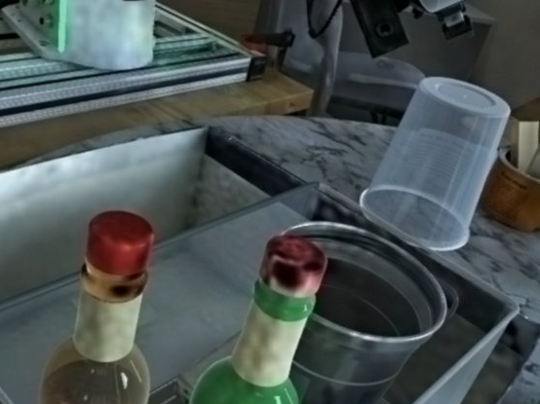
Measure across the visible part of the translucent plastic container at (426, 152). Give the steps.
Actual size ≈ 9.4 cm
Endpoints: (393, 135), (484, 182)
Apparent size = sqrt((484 - 393)^2 + (182 - 135)^2) = 102 px
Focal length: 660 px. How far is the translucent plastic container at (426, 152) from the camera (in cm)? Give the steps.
Distance = focal length * actual size / apparent size = 660 * 9.4 / 102 = 60.8 cm
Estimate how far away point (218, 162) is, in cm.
49.7
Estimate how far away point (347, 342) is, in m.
0.311
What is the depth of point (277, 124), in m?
0.816
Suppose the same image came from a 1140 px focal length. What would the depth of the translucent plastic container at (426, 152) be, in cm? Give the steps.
Distance = focal length * actual size / apparent size = 1140 * 9.4 / 102 = 105.1 cm
